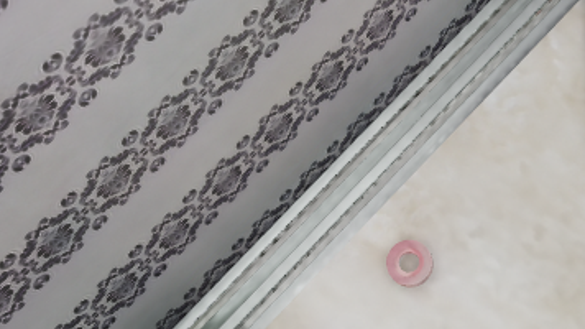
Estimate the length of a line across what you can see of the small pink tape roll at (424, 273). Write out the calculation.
Physical span ≈ 3.8 cm
Edge pixels: (393, 246), (427, 280)
Span in the image = √((427 - 393)² + (280 - 246)²) = 48 px
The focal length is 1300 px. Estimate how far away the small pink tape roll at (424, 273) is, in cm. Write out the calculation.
Distance from the camera = focal length · physical span / span in the image = 1300 · 3.8 / 48 = 102.9 cm
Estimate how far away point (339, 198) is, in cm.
114.0
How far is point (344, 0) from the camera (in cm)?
100.2
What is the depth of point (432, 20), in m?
1.14
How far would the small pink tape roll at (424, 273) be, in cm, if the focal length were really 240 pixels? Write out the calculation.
Distance from the camera = focal length · physical span / span in the image = 240 · 3.8 / 48 = 19.0 cm
